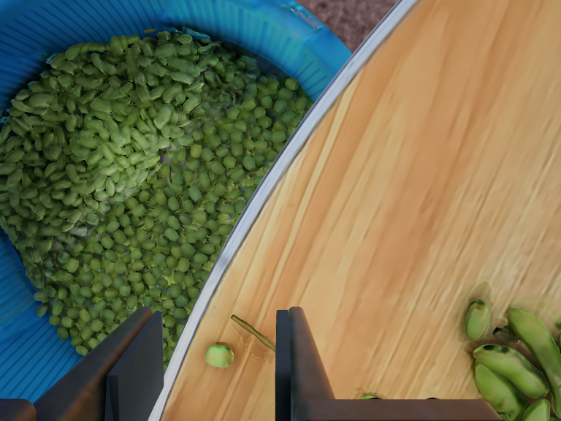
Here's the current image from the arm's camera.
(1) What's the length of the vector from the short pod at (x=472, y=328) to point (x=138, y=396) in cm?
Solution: 19.1 cm.
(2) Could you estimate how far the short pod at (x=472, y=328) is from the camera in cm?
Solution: 27.4 cm.
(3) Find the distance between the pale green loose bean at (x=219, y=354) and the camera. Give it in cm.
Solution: 27.6 cm.
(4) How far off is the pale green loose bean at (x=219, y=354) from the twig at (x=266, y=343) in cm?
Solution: 2.3 cm.
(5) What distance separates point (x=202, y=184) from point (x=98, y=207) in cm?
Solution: 10.3 cm.
